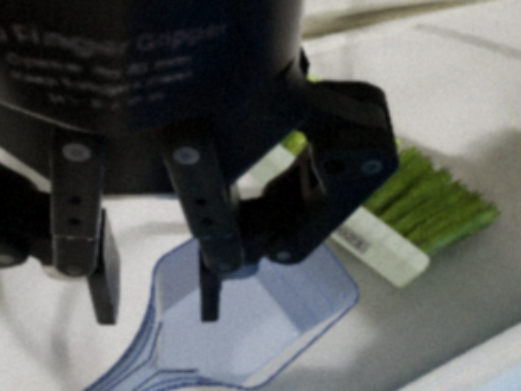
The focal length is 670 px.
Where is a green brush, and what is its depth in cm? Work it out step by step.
Pixel: (449, 215)
Edge pixels: (378, 272), (451, 174)
Size in pixels = √((451 - 378)² + (272 - 174)²) = 122 px
Actual size ≈ 6.6 cm
Distance = focal length × actual size / size in pixels = 670 × 6.6 / 122 = 36.2 cm
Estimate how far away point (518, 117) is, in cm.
43.8
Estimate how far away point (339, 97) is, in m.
0.176
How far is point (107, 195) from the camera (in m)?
0.179
